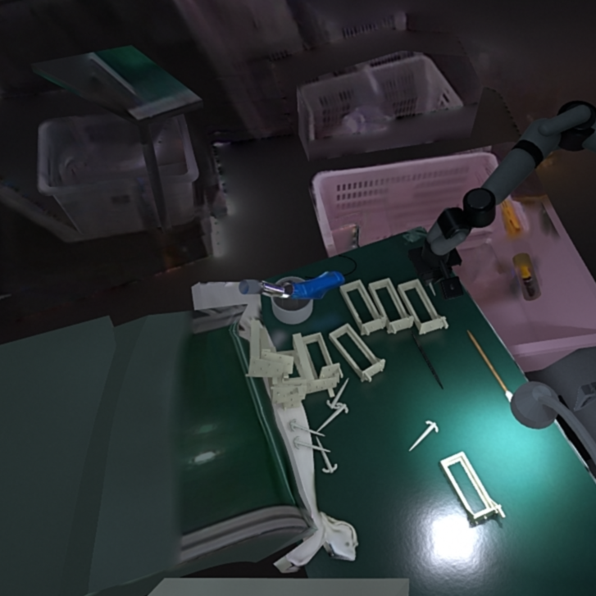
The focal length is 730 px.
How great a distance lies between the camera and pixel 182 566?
4.240 feet

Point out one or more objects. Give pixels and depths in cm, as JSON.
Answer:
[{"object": "long white cloth", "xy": [336, 538], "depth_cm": 139.9}, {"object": "round holder cup", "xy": [286, 316], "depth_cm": 165.0}, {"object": "moulding", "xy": [255, 366], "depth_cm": 149.4}]

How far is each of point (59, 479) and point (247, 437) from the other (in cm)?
35.9

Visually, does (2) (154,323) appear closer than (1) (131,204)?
Yes

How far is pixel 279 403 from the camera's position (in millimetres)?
1542

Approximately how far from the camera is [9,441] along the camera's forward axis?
142.3cm

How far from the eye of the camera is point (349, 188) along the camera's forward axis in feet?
7.099

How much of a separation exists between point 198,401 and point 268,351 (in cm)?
17.3

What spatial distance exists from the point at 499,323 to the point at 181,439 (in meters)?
1.179

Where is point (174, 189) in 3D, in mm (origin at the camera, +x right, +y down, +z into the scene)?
(-436, -381, 2584)

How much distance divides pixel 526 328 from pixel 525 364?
20.0 cm

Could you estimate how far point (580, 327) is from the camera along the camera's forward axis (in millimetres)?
1996

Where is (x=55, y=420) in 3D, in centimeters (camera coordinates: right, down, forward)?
(-47.7, 24.0, 144.7)

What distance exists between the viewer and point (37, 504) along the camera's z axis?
1353mm

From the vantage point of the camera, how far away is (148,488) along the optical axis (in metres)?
1.352

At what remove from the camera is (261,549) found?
1349 millimetres

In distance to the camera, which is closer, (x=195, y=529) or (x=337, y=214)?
(x=195, y=529)

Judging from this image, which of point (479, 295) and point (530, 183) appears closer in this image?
point (530, 183)
